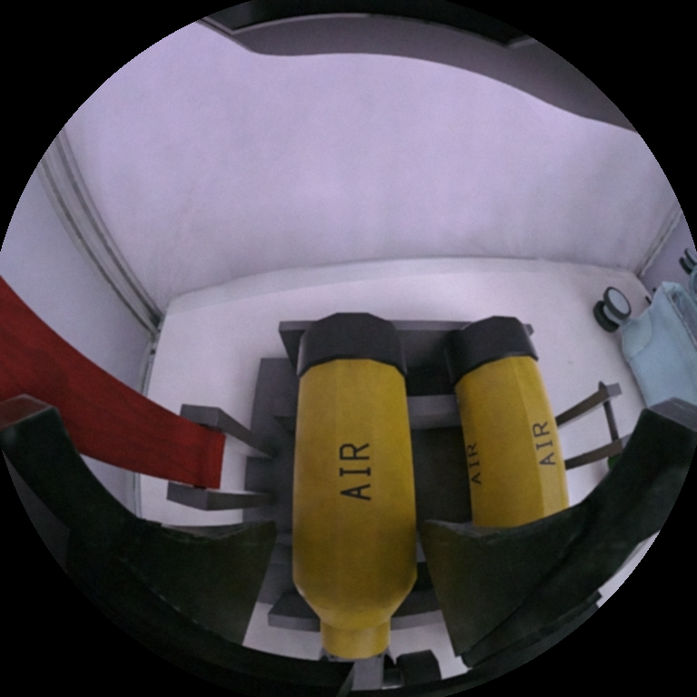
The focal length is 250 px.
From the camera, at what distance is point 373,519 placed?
8.0 centimetres

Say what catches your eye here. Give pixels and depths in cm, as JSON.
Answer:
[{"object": "bottle", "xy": [342, 549], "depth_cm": 7.3}]

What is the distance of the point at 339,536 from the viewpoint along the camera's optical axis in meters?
0.076

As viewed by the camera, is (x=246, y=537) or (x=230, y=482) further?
(x=230, y=482)

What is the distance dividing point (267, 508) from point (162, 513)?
10.0 cm

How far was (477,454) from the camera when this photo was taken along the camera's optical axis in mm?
113

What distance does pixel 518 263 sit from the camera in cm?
30.0

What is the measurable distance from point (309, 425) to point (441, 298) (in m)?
0.206

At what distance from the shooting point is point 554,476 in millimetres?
82

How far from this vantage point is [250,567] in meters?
0.064

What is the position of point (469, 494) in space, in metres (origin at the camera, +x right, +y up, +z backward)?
(0.086, -0.103, -0.141)

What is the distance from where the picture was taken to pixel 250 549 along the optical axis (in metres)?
0.067

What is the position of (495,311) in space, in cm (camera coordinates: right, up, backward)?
(16.4, 4.1, -24.4)

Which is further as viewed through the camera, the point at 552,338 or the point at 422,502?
the point at 552,338

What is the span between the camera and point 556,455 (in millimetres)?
88

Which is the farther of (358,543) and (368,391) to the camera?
(368,391)

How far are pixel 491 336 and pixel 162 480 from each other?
0.266 metres

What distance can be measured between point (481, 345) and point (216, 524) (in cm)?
21.9
